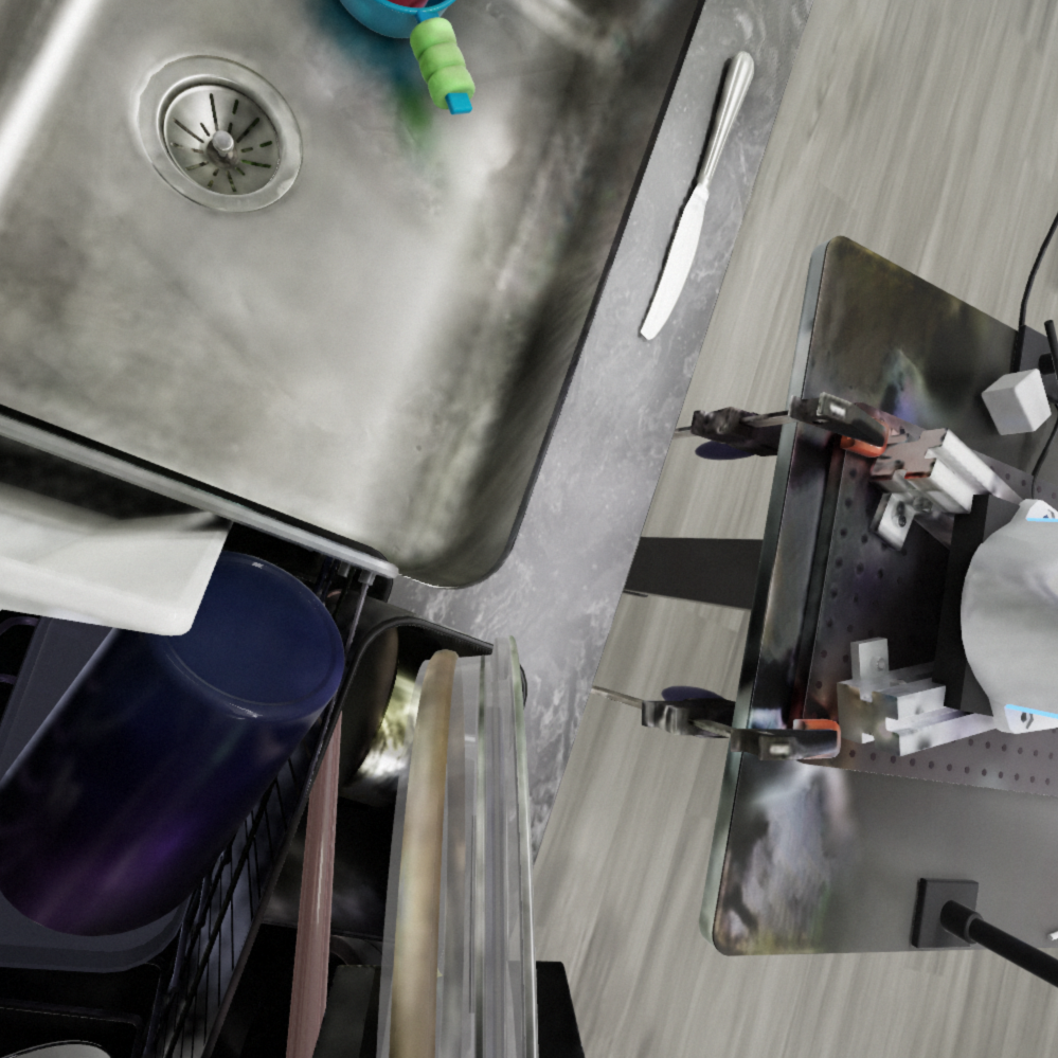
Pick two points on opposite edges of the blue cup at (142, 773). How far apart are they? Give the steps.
Physical size ~ 12.4 cm
Edge pixels: (33, 921), (290, 574)
Size in the image = sqrt((290 - 33)**2 + (921 - 574)**2) = 432 px
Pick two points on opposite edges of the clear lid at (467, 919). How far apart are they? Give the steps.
Physical size ~ 1.6 cm
Edge pixels: (384, 919), (534, 919)
Size in the image = 534 - 384 = 150 px
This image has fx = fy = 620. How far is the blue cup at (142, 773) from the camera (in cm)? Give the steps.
Depth = focal length * physical size / size in the image = 620 * 12.4 / 432 = 17.8 cm
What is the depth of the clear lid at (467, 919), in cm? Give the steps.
Depth = focal length * physical size / size in the image = 620 * 1.6 / 150 = 6.6 cm
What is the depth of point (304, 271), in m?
0.482
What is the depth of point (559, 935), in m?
1.374
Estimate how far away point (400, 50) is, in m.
0.510
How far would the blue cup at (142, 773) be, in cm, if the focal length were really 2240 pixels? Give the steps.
Depth = focal length * physical size / size in the image = 2240 * 12.4 / 432 = 64.3 cm
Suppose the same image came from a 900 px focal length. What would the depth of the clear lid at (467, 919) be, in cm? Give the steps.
Depth = focal length * physical size / size in the image = 900 * 1.6 / 150 = 9.6 cm
